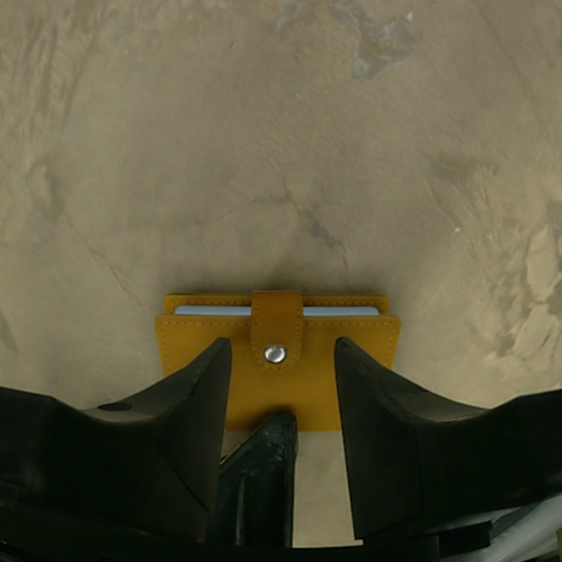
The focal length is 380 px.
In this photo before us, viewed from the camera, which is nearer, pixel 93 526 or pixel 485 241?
pixel 93 526

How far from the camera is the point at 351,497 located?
0.363 feet

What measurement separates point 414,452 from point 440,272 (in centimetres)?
12.3

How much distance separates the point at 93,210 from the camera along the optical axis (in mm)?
152

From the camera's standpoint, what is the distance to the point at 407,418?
6.8 cm

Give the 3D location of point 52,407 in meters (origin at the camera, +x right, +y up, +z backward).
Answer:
(-0.024, -0.014, -0.034)

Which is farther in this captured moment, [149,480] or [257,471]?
[257,471]

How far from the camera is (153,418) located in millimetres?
65

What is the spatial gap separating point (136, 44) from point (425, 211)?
0.461 ft

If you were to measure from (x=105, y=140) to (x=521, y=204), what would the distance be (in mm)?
192

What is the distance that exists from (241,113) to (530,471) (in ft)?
0.469

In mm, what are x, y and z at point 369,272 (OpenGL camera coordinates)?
(40, 4, -168)

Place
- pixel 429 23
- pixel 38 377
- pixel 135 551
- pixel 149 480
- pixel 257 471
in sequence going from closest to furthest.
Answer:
pixel 135 551 → pixel 149 480 → pixel 429 23 → pixel 257 471 → pixel 38 377

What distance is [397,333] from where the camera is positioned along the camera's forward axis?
0.157 meters

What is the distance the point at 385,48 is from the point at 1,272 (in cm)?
21.5

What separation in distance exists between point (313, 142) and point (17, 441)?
13.9 cm

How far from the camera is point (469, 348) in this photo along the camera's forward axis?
0.189 meters

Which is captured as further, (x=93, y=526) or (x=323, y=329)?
(x=323, y=329)

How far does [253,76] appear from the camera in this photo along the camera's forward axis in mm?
131

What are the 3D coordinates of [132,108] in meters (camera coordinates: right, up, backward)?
(-0.060, 0.070, -0.134)

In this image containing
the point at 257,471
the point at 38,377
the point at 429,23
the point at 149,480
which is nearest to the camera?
the point at 149,480

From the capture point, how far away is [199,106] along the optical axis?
135 mm

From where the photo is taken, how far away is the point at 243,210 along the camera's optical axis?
15.4cm
